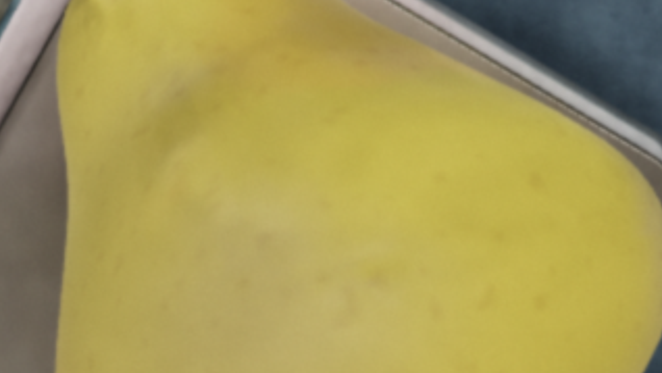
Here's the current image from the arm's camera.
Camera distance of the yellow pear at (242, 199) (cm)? 13.0
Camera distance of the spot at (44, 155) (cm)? 19.5
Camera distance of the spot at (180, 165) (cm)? 13.7
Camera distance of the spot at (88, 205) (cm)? 14.9
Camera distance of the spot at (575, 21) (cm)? 21.0
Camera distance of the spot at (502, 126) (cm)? 13.9
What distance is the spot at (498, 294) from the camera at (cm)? 12.6
